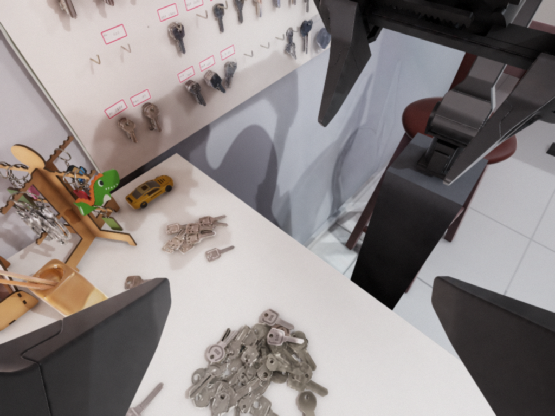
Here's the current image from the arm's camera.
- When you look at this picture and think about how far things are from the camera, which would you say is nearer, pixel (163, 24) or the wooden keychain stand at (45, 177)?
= wooden keychain stand at (45, 177)
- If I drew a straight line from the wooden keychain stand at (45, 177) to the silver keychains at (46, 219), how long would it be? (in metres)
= 0.053
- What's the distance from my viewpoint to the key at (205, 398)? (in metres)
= 0.369
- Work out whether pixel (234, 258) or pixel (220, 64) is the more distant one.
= pixel (220, 64)
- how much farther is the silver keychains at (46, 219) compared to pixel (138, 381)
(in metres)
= 0.320
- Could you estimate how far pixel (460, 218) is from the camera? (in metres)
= 1.324
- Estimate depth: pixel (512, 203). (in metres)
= 1.622
